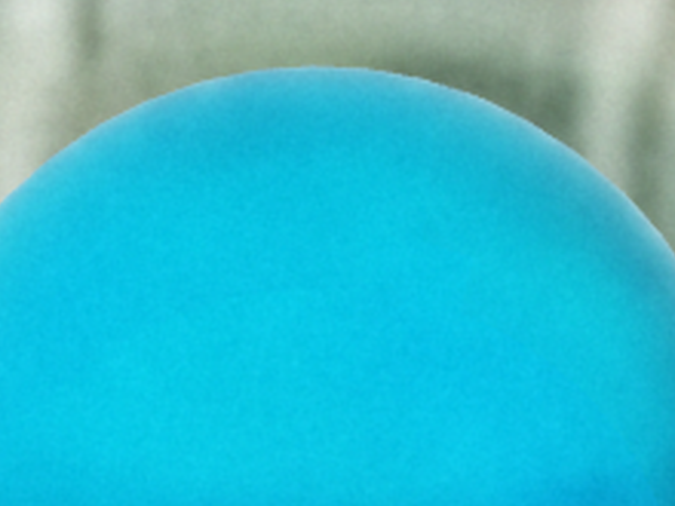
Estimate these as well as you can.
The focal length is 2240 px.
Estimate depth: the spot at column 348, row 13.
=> 18.8 centimetres
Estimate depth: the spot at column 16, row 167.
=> 19.1 centimetres
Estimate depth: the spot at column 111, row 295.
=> 14.2 centimetres
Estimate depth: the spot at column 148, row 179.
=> 14.7 centimetres
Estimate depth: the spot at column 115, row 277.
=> 14.2 centimetres
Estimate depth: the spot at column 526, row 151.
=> 15.3 centimetres
